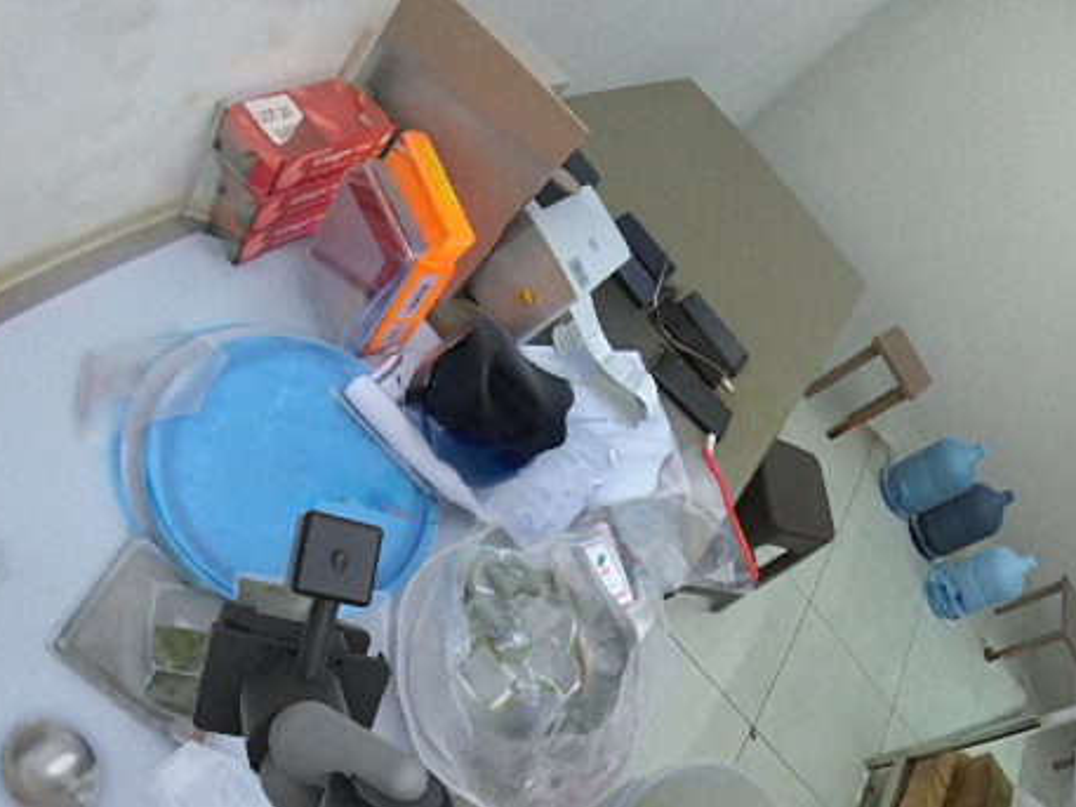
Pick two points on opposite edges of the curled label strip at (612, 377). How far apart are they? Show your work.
True size ≈ 18.2 cm
Edges: (567, 317), (642, 417)
Size in the image = sqrt((642 - 567)^2 + (417 - 317)^2) = 125 px
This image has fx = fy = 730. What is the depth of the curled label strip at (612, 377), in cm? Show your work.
Depth = focal length * true size / size in the image = 730 * 18.2 / 125 = 106.3 cm
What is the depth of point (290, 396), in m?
0.759
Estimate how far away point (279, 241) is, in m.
0.844
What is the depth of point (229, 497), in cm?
66.4
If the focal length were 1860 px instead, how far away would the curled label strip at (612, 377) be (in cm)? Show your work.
Depth = focal length * true size / size in the image = 1860 * 18.2 / 125 = 270.8 cm
